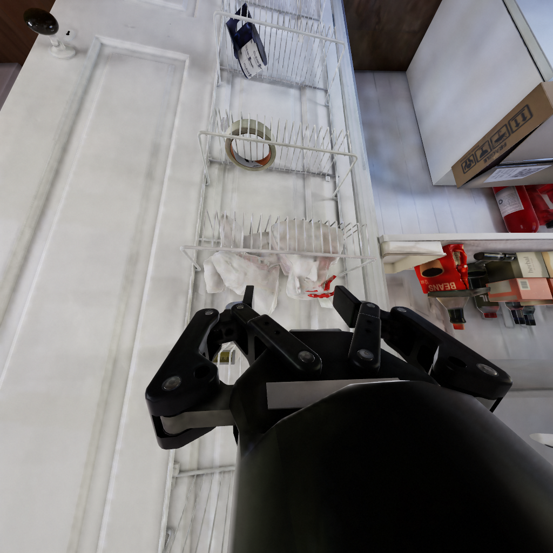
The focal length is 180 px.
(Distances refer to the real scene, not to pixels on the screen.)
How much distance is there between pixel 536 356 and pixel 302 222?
1134 millimetres

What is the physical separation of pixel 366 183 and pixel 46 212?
73.2 centimetres

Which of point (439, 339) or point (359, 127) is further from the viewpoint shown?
point (359, 127)

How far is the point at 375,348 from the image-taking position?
7.8cm

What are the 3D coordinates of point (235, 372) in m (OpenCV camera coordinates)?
(-0.074, 0.171, 0.315)

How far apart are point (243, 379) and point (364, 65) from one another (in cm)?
165.7

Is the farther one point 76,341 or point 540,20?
point 540,20

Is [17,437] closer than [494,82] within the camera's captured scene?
Yes

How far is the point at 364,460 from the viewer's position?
29 mm

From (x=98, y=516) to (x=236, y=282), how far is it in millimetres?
384

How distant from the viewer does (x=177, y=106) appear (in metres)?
0.43

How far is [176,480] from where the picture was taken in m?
0.27

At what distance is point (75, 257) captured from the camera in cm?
31.9

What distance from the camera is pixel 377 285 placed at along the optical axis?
17.23 inches

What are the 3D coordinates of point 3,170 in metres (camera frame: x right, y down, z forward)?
(-0.513, -0.199, 0.332)

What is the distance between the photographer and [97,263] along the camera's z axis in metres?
0.32

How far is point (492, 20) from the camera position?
0.62 m
